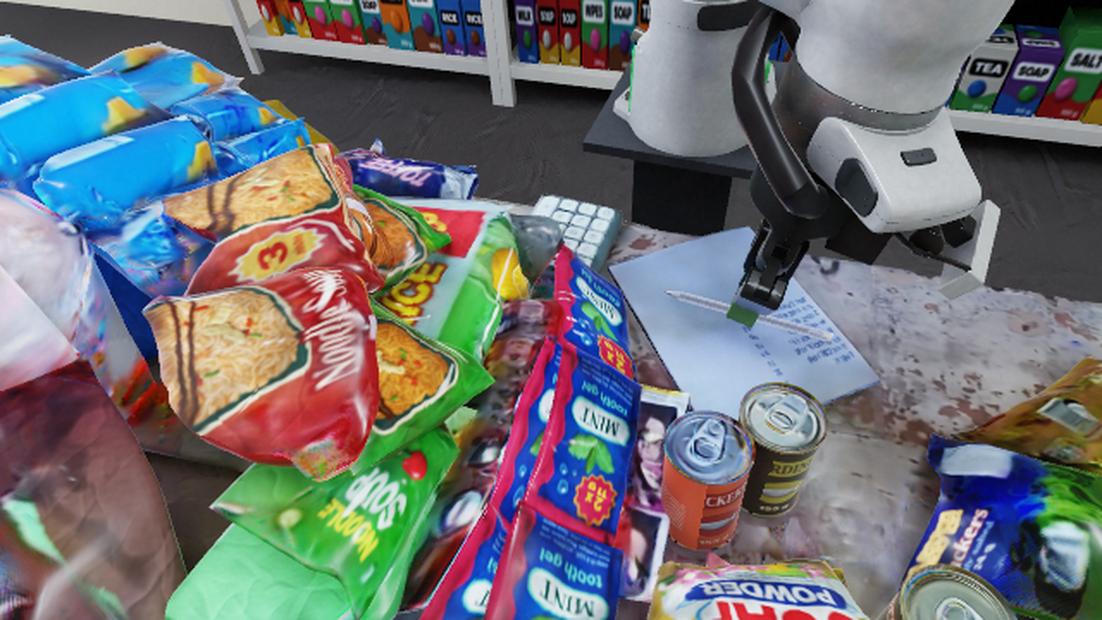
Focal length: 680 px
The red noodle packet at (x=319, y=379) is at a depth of 34.9 centimetres.
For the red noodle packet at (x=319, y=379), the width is 10.8 centimetres.
